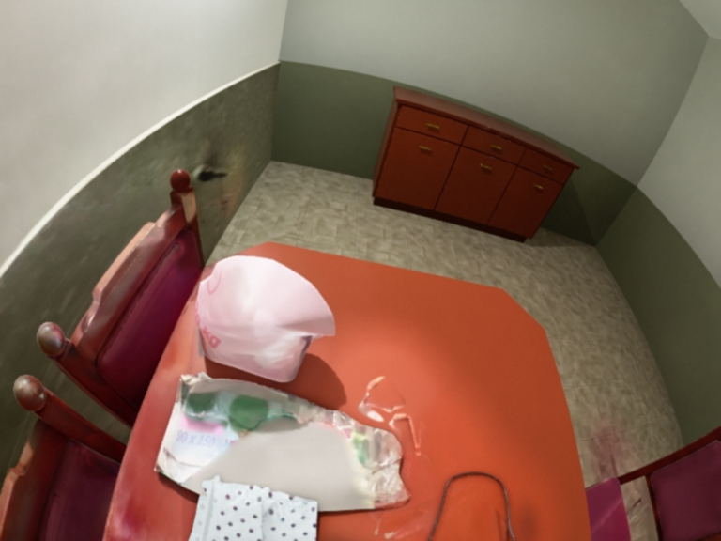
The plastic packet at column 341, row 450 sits 17.7 inches from the camera.
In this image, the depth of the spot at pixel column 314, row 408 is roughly 19.6 inches.
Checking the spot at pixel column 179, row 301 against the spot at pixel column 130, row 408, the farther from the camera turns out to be the spot at pixel column 179, row 301.
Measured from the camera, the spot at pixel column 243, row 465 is 15.7 inches away.
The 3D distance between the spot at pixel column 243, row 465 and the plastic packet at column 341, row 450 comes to 6.2 inches.
